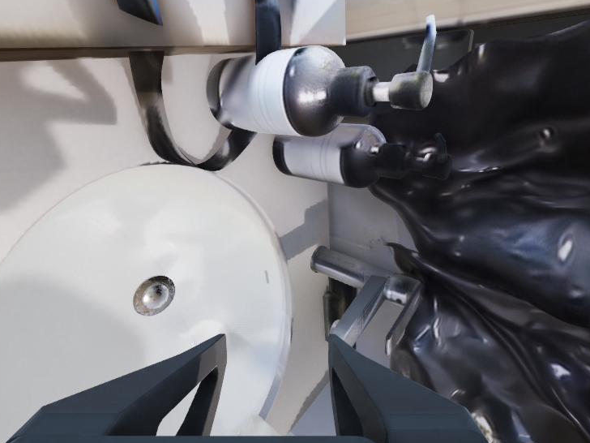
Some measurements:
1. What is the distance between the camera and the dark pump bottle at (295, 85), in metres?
0.196m
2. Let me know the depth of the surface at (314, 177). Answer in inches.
12.4in
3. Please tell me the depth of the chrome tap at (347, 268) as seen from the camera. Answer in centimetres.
40.9cm
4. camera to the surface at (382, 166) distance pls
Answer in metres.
0.269m
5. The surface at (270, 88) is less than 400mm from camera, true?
yes
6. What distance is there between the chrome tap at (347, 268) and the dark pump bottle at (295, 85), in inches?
10.6in
